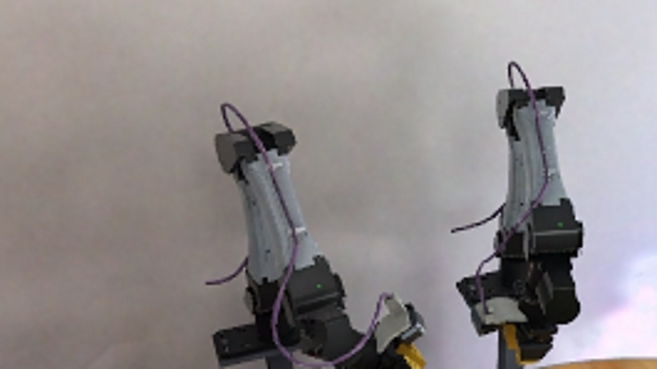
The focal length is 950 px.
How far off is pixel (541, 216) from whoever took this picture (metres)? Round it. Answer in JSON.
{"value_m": 1.4}
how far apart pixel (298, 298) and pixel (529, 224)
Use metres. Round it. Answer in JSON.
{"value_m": 0.4}
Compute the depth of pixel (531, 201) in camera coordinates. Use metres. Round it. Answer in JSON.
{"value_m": 1.4}
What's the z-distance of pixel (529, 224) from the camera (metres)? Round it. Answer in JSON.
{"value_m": 1.4}
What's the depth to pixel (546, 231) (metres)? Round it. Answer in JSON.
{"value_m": 1.4}
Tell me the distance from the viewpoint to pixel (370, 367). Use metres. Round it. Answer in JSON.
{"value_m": 1.4}
